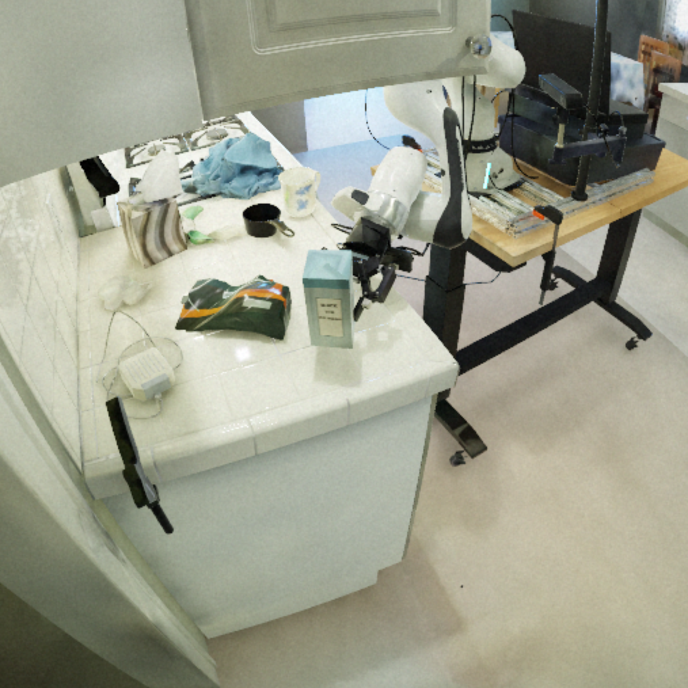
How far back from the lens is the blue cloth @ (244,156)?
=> It's about 1.333 m away.
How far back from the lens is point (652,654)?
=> It's about 1.217 m away.
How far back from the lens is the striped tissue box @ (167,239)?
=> It's about 1.101 m away.
